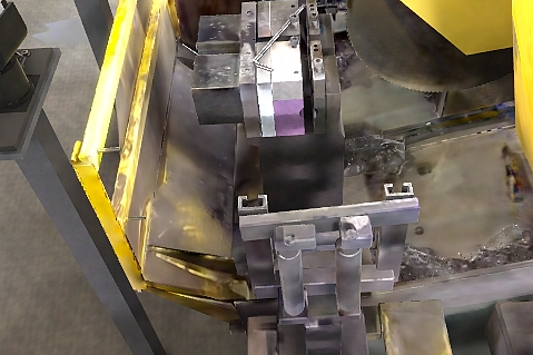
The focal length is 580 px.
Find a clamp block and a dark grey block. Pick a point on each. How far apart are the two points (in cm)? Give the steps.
Clamp block: pixel (280, 81), depth ≈ 99.7 cm
Dark grey block: pixel (225, 101), depth ≈ 104.0 cm
Offset in the image plane ≈ 10.6 cm
Depth offset = 104.0 - 99.7 = 4.3 cm
Straight-line distance = sqrt(offset in the image plane^2 + depth offset^2) = sqrt(10.6^2 + 4.3^2) = 11.4 cm
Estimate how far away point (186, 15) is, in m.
1.51
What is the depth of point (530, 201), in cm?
115.6
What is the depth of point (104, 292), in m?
1.24
